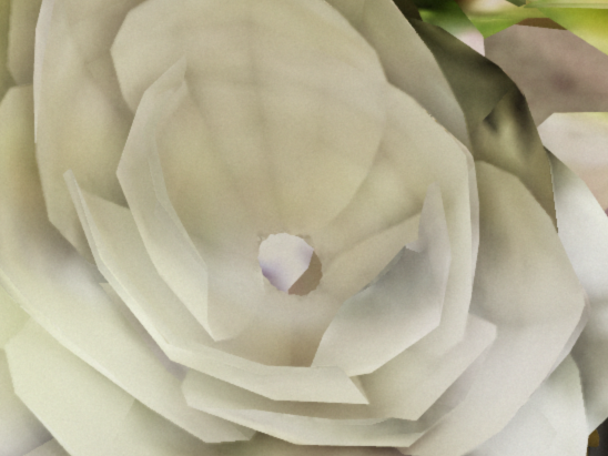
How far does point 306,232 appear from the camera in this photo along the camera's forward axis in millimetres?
33

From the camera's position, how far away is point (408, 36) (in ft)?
0.08

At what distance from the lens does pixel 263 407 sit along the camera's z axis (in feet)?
0.08

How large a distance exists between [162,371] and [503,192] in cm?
1.6

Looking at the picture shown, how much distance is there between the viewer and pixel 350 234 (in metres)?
0.03

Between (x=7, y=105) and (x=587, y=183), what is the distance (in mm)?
64

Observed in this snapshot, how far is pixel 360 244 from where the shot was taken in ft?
0.11

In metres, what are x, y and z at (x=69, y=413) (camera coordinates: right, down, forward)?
(-0.007, 0.005, 0.018)

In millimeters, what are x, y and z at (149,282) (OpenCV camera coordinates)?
(-6, 2, 23)

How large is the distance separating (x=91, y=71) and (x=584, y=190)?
0.079 feet

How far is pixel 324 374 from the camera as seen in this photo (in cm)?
1.8

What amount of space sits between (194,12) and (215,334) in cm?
1.2

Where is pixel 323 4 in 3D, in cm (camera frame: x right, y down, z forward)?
(0.1, -0.7, 1.9)

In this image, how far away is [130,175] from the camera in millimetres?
19

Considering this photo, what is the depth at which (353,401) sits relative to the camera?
0.066 feet

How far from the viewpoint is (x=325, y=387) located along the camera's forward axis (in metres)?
0.02
